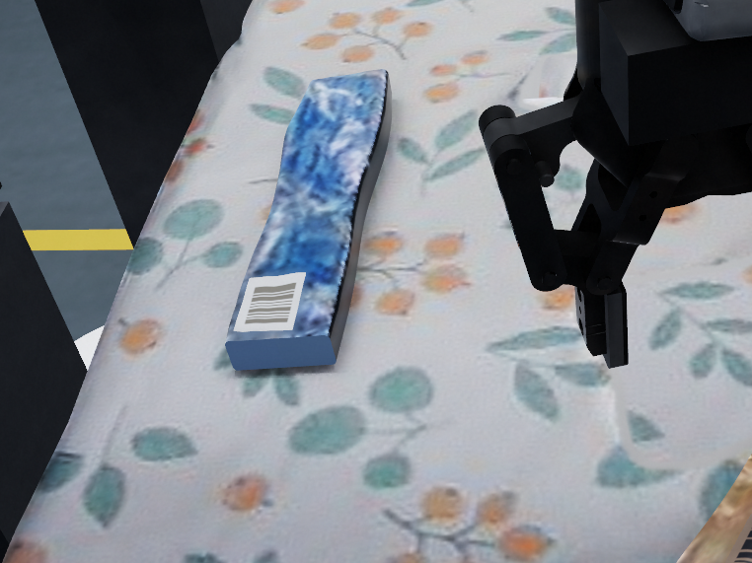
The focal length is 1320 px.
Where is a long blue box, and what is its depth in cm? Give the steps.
Position in the image: (350, 137)
Edge pixels: (270, 209), (362, 232)
Apparent size = sqrt((362 - 270)**2 + (232 - 209)**2) = 95 px
Actual size ~ 4.9 cm
Depth = focal length * actual size / apparent size = 1320 * 4.9 / 95 = 68.1 cm
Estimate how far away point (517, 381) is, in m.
0.59
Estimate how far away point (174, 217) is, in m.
0.72
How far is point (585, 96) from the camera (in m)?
0.39
